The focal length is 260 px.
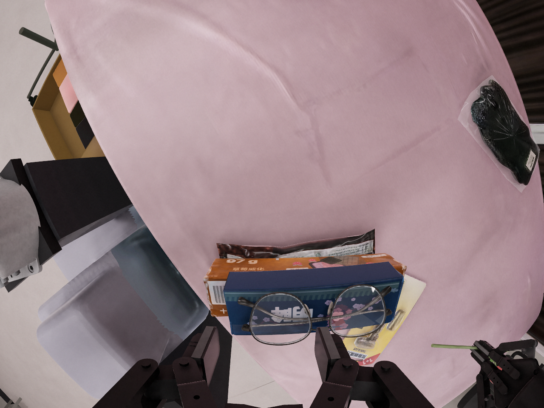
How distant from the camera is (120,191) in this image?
56.2 centimetres

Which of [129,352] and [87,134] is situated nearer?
[129,352]

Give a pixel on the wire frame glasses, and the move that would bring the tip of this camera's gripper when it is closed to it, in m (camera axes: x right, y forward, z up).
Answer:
(359, 317), offset (0.079, 0.054, -0.012)

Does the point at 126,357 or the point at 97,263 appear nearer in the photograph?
the point at 126,357

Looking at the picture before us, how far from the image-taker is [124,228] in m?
0.69

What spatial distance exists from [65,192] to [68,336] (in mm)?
256

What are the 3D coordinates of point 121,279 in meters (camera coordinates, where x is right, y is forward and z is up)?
(-0.306, 0.453, -0.153)

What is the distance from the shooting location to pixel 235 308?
0.22 m

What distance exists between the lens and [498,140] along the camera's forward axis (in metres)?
0.32

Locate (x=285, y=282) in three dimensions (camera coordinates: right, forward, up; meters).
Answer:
(0.012, 0.221, -0.069)

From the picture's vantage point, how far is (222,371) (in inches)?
22.11

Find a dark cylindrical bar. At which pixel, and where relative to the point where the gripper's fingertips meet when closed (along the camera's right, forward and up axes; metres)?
(35, 36), offset (-0.974, 0.438, 0.778)

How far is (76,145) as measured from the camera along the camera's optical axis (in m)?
0.74

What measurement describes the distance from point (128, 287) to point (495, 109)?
2.503 ft

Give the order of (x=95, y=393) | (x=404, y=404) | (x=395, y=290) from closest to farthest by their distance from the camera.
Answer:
1. (x=404, y=404)
2. (x=395, y=290)
3. (x=95, y=393)

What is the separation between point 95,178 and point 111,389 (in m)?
0.53

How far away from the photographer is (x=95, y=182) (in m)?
0.47

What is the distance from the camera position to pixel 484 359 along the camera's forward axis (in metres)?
0.24

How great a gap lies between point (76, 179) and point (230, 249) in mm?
363
